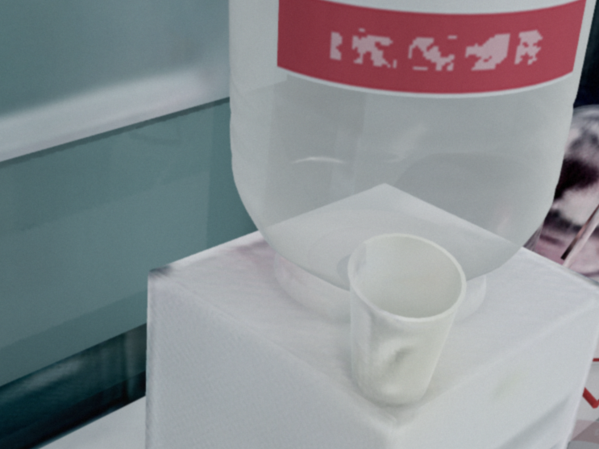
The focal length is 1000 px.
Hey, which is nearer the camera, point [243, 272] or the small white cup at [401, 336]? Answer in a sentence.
Between point [243, 272] and the small white cup at [401, 336], the one closer to the camera is the small white cup at [401, 336].
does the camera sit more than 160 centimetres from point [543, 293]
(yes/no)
No.
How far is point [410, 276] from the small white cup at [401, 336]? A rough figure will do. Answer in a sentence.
The distance from point [410, 276] to the small white cup at [401, 336] is 8 centimetres.
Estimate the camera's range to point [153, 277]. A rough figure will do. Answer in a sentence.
Point [153, 277] appears at a camera distance of 83 centimetres.
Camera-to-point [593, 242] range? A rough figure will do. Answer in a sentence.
The camera is separated from point [593, 242] by 175 centimetres.
